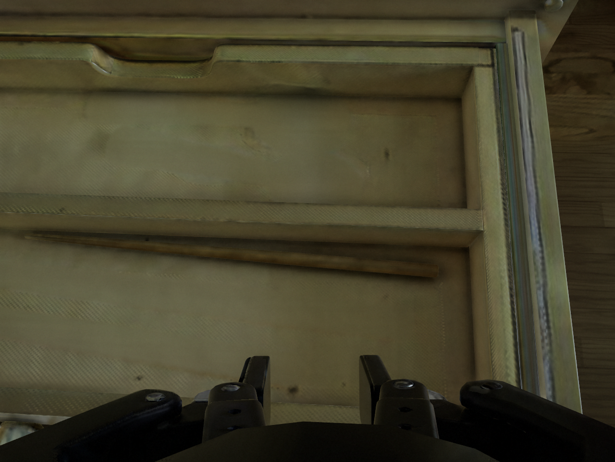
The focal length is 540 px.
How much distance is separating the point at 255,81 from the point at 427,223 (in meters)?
0.137

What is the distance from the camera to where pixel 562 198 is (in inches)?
45.00

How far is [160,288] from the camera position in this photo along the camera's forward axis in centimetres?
29.4

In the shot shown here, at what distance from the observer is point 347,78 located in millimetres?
314

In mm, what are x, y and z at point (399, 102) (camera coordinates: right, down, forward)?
(56, -78, 327)

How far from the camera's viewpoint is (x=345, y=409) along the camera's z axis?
0.237 m

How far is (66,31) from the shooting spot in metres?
0.323

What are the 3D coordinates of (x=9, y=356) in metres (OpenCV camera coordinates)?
(-0.158, 0.066, 0.285)

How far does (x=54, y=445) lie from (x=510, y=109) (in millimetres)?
265

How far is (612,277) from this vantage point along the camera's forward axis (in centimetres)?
108.2

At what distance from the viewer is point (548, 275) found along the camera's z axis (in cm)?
25.2

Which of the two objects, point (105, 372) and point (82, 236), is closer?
point (105, 372)

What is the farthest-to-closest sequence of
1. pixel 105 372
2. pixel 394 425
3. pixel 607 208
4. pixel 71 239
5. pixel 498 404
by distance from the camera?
pixel 607 208
pixel 71 239
pixel 105 372
pixel 498 404
pixel 394 425

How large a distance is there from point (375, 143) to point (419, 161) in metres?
0.028

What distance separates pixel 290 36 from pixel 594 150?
42.24 inches

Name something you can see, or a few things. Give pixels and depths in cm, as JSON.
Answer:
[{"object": "brown wooden chopstick", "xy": [219, 252], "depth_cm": 29.3}]

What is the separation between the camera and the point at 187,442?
128 mm

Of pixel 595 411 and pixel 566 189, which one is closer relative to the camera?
pixel 595 411
